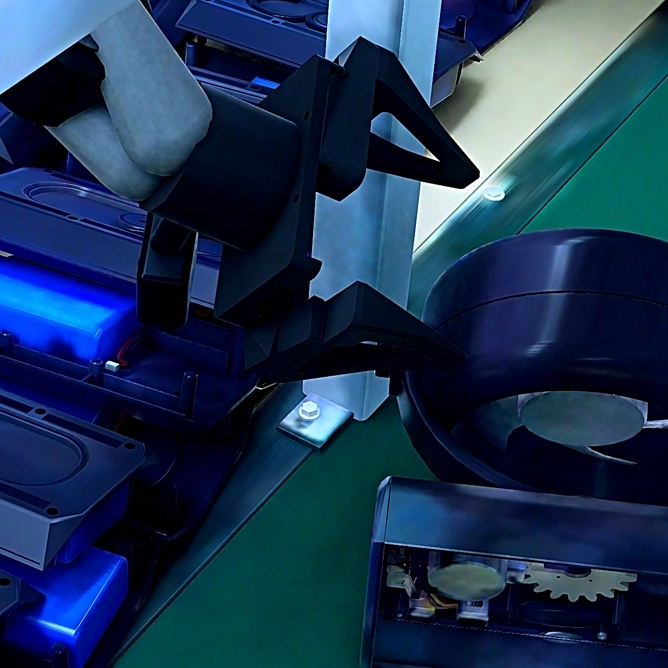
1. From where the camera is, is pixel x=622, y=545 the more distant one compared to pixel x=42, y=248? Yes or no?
No.
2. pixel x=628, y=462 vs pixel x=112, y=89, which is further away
Pixel x=628, y=462.
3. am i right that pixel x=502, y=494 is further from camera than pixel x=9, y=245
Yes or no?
No.
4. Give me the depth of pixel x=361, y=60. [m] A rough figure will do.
0.80 m.
